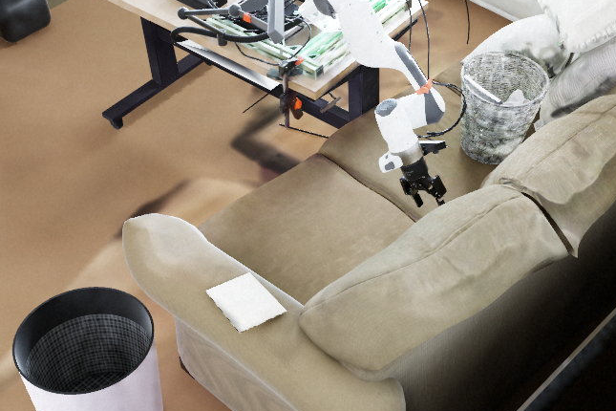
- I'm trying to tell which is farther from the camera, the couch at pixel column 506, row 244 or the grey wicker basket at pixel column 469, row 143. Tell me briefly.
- The grey wicker basket, by depth.
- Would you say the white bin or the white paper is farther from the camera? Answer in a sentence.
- I think the white bin.
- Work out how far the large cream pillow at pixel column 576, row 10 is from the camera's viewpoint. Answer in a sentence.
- Its depth is about 317 centimeters.
